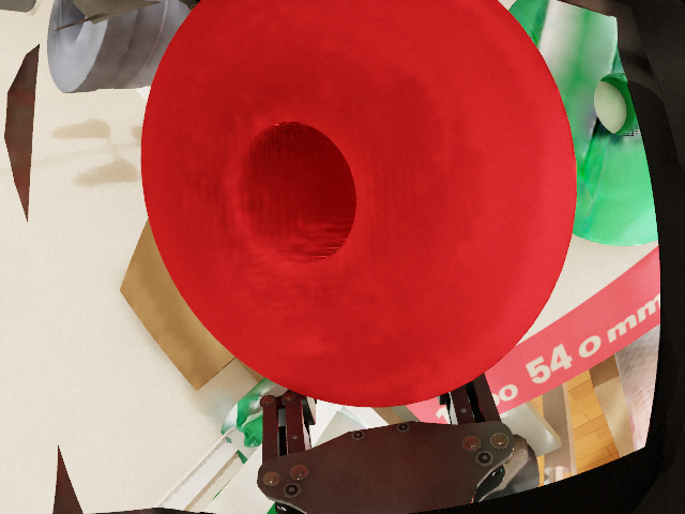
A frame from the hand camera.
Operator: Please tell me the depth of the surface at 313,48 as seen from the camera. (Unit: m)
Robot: Roughly 0.093 metres.
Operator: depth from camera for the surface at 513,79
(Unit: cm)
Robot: Somewhere near 7.4 centimetres.
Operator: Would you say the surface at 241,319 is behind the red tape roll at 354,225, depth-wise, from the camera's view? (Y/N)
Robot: Y.
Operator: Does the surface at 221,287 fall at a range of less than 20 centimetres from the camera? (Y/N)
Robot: Y.
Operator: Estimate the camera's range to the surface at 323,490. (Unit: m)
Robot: 0.098 metres.
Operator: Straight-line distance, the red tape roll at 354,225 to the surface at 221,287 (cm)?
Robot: 6.9 centimetres or so.
